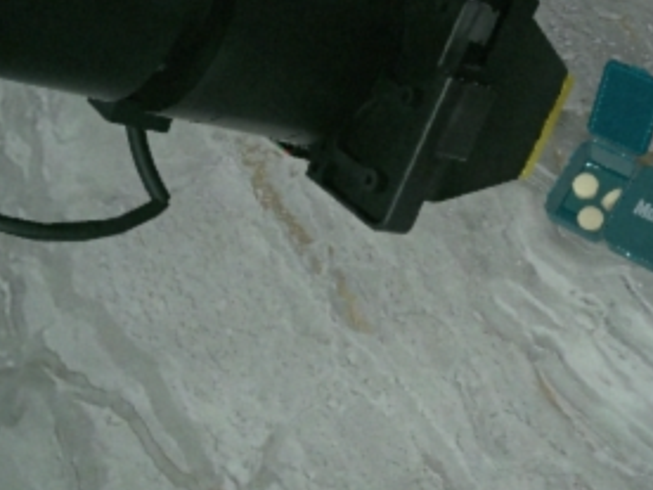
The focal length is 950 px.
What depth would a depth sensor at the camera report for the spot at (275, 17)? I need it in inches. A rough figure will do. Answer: 8
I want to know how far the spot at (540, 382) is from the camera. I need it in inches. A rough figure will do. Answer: 16
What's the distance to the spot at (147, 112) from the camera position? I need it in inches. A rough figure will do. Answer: 9
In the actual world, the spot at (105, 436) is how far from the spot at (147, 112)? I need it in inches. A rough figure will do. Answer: 10
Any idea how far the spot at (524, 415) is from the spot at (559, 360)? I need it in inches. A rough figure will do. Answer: 1
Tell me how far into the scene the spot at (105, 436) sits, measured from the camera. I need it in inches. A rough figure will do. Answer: 18
